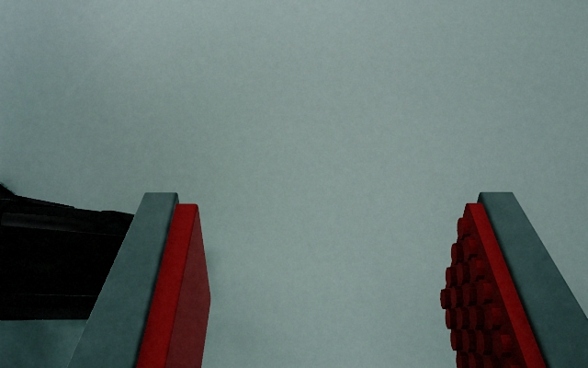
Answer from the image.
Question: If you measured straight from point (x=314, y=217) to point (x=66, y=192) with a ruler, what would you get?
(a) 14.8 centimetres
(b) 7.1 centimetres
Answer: a

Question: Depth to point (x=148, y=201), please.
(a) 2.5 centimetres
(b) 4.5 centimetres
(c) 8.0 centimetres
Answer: c

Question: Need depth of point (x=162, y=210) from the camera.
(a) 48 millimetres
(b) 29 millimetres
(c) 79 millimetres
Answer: c

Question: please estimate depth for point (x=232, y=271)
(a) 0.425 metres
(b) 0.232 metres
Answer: b

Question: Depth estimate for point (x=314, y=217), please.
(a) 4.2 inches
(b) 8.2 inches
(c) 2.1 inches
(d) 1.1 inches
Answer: b

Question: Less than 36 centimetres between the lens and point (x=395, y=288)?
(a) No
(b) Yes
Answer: b

